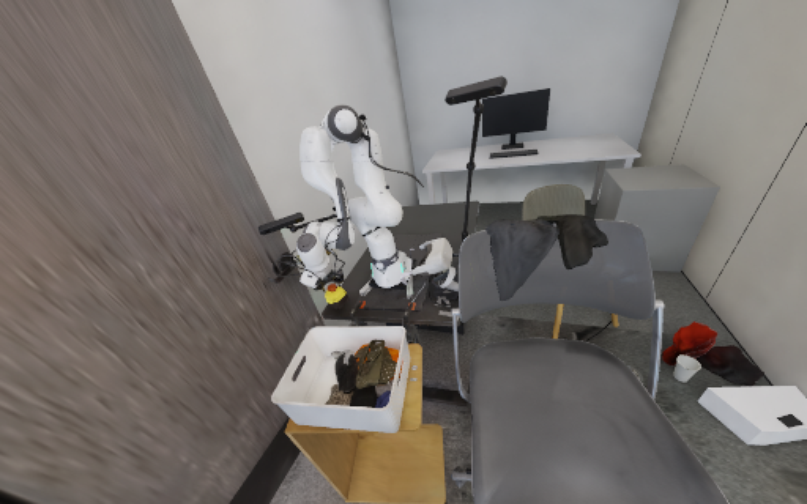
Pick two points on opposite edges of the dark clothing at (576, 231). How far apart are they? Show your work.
Physical size ≈ 10.7 cm
Opposite edges: (559, 241), (595, 221)
Size in the image = √((595 - 559)² + (241 - 221)²) = 41 px
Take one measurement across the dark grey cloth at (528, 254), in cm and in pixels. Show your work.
Physical size ≈ 15.2 cm
Opposite edges: (493, 261), (549, 251)
Size in the image = √((549 - 493)² + (261 - 251)²) = 57 px
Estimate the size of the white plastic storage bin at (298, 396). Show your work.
Physical size ≈ 40.4 cm
Opposite edges: (287, 370), (406, 380)
Size in the image = √((406 - 287)² + (380 - 370)²) = 119 px
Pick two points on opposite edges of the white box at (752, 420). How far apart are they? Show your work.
Physical size ≈ 24.4 cm
Opposite edges: (752, 386), (752, 443)
Size in the image = 443 - 386 = 57 px
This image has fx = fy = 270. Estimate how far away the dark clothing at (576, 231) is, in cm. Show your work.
Depth = focal length × physical size / size in the image = 270 × 10.7 / 41 = 70.5 cm
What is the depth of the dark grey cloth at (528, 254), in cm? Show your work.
Depth = focal length × physical size / size in the image = 270 × 15.2 / 57 = 72.0 cm
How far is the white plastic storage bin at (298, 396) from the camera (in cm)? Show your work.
Depth = focal length × physical size / size in the image = 270 × 40.4 / 119 = 91.7 cm
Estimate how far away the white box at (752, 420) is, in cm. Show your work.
Depth = focal length × physical size / size in the image = 270 × 24.4 / 57 = 115.6 cm
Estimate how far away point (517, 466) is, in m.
0.660
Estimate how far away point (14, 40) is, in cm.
57.3
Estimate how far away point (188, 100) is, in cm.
86.5
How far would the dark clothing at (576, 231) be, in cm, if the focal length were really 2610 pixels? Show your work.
Depth = focal length × physical size / size in the image = 2610 × 10.7 / 41 = 681.1 cm
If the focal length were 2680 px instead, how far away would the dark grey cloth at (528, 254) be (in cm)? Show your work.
Depth = focal length × physical size / size in the image = 2680 × 15.2 / 57 = 714.7 cm
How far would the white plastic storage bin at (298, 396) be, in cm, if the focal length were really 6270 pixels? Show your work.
Depth = focal length × physical size / size in the image = 6270 × 40.4 / 119 = 2128.6 cm
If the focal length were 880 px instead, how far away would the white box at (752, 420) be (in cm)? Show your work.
Depth = focal length × physical size / size in the image = 880 × 24.4 / 57 = 376.7 cm
